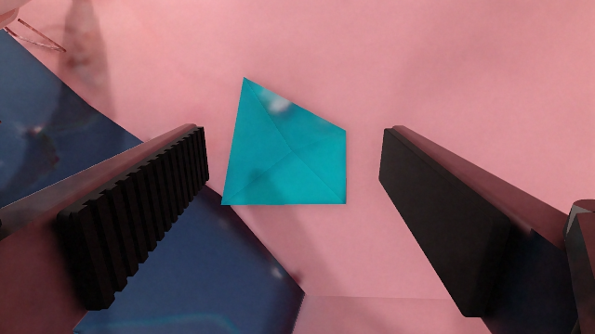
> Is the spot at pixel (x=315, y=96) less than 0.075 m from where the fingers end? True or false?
true
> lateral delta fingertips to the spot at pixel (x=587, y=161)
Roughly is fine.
0.13 m right
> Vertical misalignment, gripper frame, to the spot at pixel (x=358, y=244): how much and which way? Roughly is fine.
0.05 m down
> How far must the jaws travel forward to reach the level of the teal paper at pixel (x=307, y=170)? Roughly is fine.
0.02 m
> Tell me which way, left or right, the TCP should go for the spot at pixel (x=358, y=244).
right
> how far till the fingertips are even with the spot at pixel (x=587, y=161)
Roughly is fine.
0.02 m
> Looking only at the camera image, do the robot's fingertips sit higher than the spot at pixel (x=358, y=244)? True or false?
true
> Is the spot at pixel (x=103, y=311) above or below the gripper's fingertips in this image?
below
